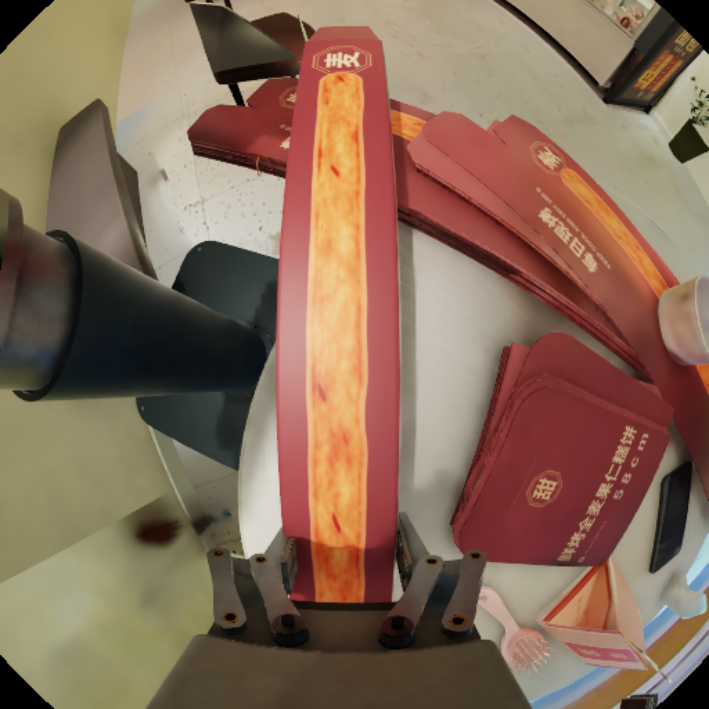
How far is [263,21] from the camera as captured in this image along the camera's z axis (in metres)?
0.654

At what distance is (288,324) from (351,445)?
0.210 ft

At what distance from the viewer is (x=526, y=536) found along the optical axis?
0.699ft

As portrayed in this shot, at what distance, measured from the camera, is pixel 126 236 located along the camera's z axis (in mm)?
569

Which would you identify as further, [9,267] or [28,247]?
[28,247]

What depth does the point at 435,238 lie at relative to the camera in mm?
251

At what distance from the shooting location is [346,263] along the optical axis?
0.150 meters

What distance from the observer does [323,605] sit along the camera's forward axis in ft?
0.302

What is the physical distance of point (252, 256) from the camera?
758 mm

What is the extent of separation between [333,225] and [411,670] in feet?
0.585

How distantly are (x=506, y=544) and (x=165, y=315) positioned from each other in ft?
1.316

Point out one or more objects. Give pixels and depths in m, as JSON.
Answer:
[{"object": "long maroon cardboard box", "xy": [346, 500], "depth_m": 0.145}, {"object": "flat maroon sleeves", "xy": [470, 500], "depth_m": 0.215}, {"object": "flat maroon card", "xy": [589, 486], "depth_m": 0.206}]

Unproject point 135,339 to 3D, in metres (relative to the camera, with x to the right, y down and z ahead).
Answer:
(-0.206, -0.014, 0.252)

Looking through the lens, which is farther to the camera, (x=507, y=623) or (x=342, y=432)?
(x=507, y=623)

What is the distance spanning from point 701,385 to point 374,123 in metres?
0.413

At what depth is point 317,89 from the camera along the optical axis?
0.155 m

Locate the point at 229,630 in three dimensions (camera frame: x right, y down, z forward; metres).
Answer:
(-0.040, 0.088, 0.070)

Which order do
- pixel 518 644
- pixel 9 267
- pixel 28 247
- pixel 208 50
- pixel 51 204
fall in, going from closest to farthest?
1. pixel 9 267
2. pixel 28 247
3. pixel 518 644
4. pixel 208 50
5. pixel 51 204
